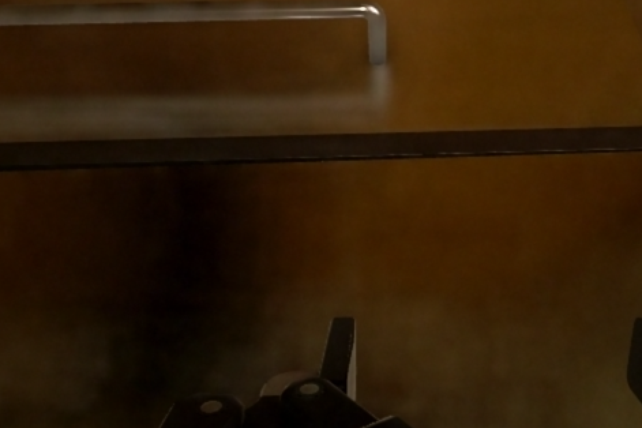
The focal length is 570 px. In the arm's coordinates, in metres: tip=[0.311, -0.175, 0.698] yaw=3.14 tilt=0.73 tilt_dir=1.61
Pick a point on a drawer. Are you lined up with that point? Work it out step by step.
Drawer: pixel (250, 7)
Where the gripper would land, going straight down: above the image
Error right in the image ~ -0.095 m
Error up in the image ~ -0.028 m
Image right, in the arm's axes = (cos(yaw), sin(yaw)) = (cos(3.14), sin(3.14)) = (-1.000, 0.002)
Image up, in the arm's axes = (-sin(yaw), cos(yaw)) = (-0.002, -1.000)
Move = error right * image right + error up * image up = -0.095 * (-1.000, 0.002) + (-0.028) * (-0.002, -1.000) = (0.095, 0.028) m
Goal = tip + move = (0.311, -0.175) + (0.095, 0.028) = (0.406, -0.147) m
Distance to move = sqrt(0.095**2 + 0.028**2) = 0.099 m
Lined up (within 0.02 m)? 0.099 >= 0.02, so no
